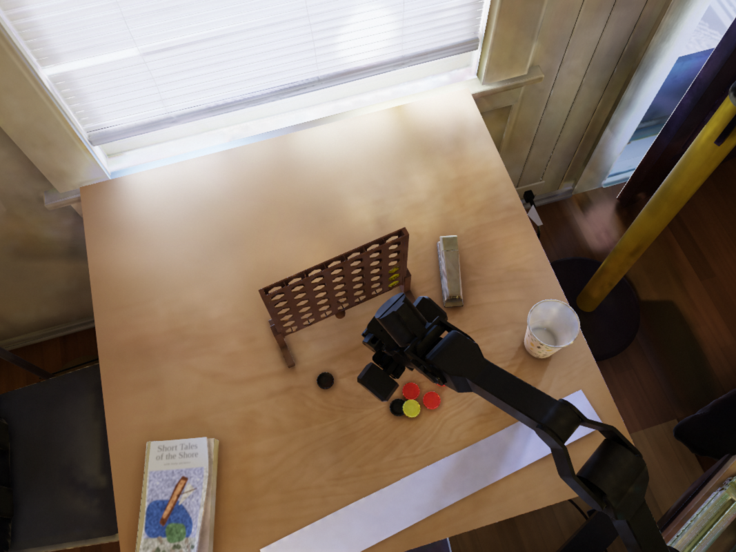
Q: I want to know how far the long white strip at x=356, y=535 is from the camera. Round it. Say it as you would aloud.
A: one hundred four centimetres
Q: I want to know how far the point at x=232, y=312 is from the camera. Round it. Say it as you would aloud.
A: one hundred twenty-one centimetres
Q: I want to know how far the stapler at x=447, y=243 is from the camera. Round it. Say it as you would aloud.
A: one hundred twenty centimetres
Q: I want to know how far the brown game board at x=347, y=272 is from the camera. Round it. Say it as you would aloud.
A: one hundred two centimetres
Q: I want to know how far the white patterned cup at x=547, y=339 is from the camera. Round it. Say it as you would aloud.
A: one hundred seventeen centimetres
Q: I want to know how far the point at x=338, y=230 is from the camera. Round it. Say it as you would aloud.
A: one hundred twenty-eight centimetres
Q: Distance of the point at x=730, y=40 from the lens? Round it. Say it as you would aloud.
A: one hundred forty-four centimetres
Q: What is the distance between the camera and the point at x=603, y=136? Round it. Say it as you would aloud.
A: one hundred eighty-seven centimetres
